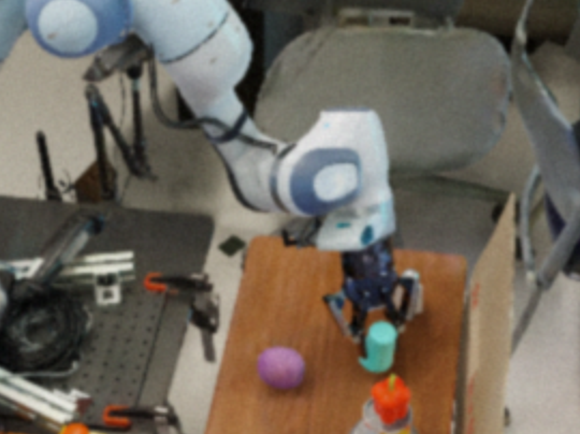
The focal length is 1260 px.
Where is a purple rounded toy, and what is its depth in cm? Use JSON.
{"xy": [284, 362], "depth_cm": 181.3}
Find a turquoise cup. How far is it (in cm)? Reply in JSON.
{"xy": [383, 336], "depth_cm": 178.0}
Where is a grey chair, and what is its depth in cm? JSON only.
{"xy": [566, 168], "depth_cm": 217.3}
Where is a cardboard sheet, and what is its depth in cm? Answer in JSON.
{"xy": [482, 404], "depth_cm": 174.9}
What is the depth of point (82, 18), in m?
1.43
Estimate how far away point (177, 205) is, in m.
3.20
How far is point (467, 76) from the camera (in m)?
2.63
